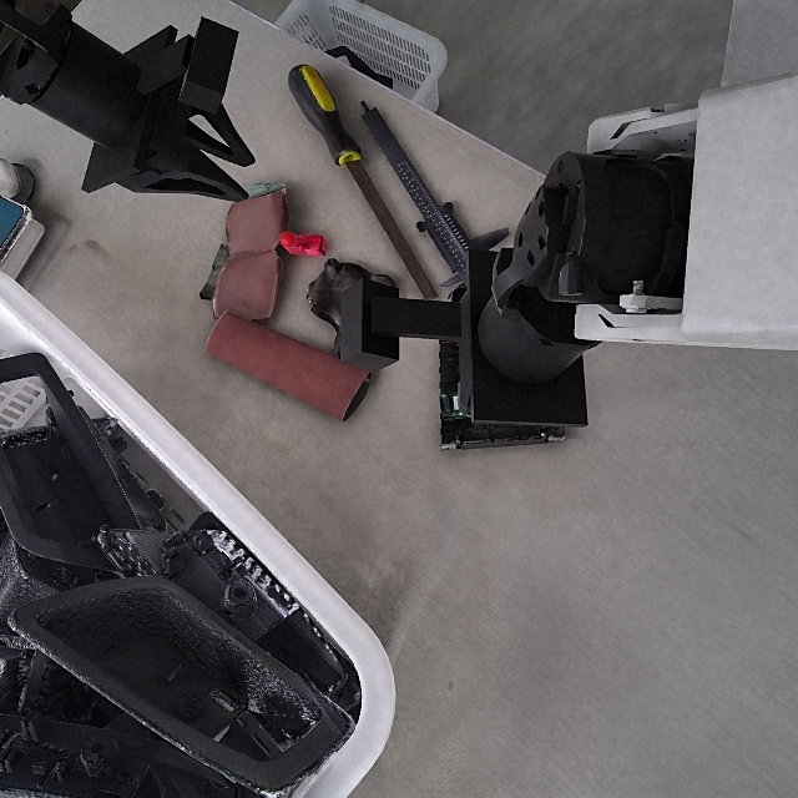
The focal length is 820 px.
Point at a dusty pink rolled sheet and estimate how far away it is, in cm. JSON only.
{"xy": [228, 341], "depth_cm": 69.5}
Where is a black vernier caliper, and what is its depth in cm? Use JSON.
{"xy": [445, 237], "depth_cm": 67.6}
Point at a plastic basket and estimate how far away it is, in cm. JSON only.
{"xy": [314, 10], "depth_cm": 159.2}
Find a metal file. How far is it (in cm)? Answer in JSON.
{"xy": [322, 116], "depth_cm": 71.7}
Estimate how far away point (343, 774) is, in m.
0.450
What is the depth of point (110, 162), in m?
0.523
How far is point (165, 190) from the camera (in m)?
0.570
